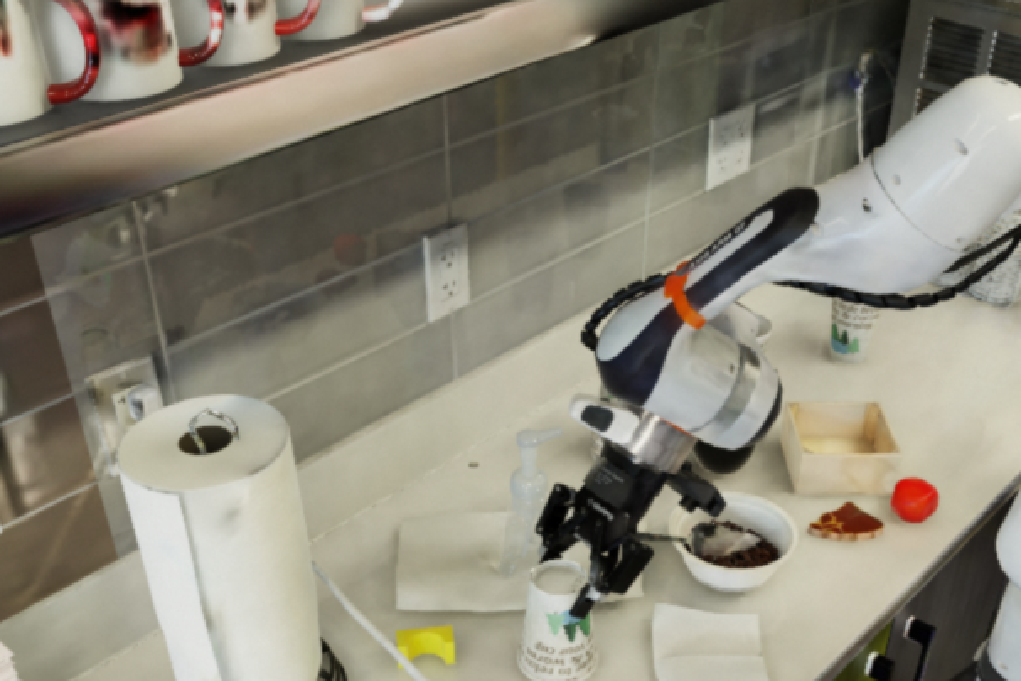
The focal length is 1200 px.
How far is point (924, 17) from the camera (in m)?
2.007
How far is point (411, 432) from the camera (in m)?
1.552
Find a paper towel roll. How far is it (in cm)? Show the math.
Pixel: (231, 523)
Endpoints: (148, 580), (308, 537)
Span in the image = √((308 − 148)² + (580 − 537)²) = 166 px
Physical span ≈ 14.7 cm
Depth = focal length × physical span / span in the image = 1200 × 14.7 / 166 = 106.3 cm
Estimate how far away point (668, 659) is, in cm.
131.5
